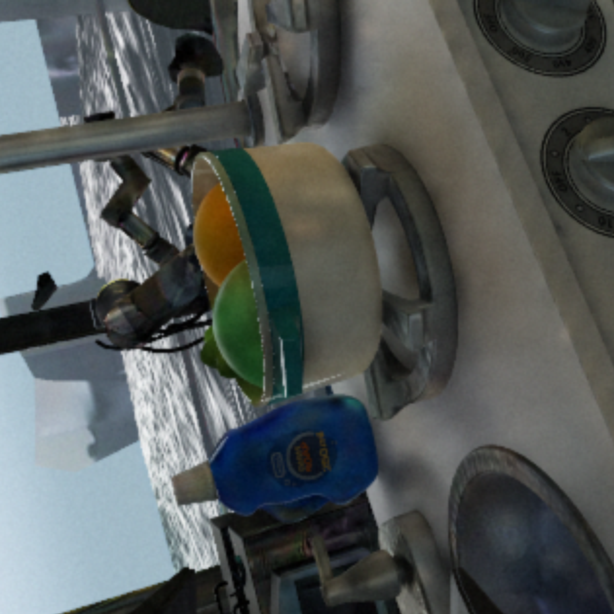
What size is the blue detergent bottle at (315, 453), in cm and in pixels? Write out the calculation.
Actual span: about 10.2 cm
Endpoints: (216, 491), (372, 432)
Span in pixels = sqrt((372 - 216)^2 + (491 - 432)^2) = 167 px
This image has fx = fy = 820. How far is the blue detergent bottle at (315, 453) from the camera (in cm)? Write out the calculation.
Distance from the camera = focal length * actual span / span in pixels = 820 * 10.2 / 167 = 50.1 cm
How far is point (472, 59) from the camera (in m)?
0.318
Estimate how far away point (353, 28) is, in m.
0.397
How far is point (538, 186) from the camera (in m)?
0.311
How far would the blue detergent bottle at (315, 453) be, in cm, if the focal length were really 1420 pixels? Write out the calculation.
Distance from the camera = focal length * actual span / span in pixels = 1420 * 10.2 / 167 = 86.7 cm
